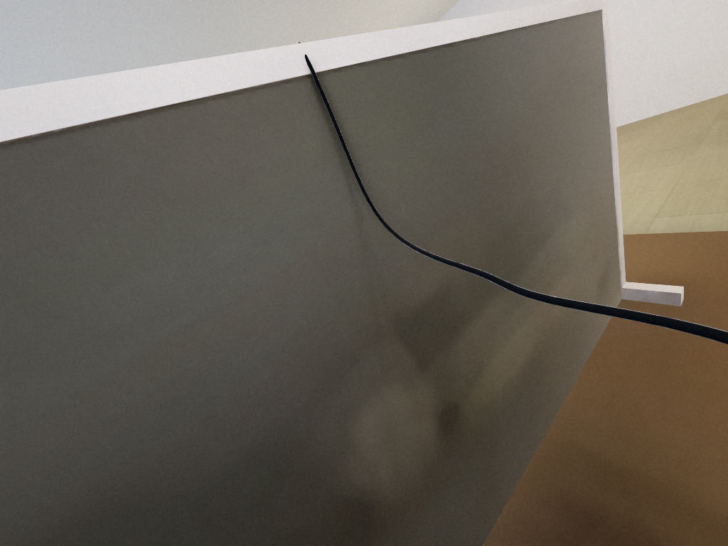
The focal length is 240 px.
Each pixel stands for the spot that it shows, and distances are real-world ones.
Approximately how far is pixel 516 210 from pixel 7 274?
71.1 cm

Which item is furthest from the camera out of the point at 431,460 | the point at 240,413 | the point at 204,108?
the point at 431,460

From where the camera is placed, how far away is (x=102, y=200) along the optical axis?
20.4 centimetres

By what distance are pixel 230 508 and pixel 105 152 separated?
14.99 inches

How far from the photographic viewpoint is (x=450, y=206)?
0.425 m

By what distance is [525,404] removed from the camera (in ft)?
2.078

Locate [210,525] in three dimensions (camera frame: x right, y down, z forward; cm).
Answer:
(-16.8, 27.8, 26.8)

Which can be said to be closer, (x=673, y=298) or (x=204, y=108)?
(x=204, y=108)

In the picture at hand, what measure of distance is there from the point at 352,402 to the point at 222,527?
190 mm

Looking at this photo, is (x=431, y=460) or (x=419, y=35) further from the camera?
(x=431, y=460)

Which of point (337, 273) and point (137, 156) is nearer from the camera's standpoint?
point (137, 156)

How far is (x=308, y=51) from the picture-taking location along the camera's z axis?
0.910 ft

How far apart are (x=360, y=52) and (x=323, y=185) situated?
17.9 centimetres

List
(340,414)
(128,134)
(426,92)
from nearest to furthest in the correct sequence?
(128,134) → (340,414) → (426,92)

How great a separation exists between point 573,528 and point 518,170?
2.646ft

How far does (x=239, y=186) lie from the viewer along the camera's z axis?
25.5cm

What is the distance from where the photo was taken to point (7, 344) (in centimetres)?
18.4

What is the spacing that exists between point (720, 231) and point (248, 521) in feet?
6.498

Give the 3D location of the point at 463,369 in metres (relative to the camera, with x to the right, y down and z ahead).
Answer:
(0.196, 0.191, 0.483)

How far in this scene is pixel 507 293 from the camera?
54.6cm

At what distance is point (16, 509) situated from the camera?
0.634ft

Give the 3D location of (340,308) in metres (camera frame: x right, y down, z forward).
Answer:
(-0.031, 0.048, 0.329)

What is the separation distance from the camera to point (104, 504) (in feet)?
0.723
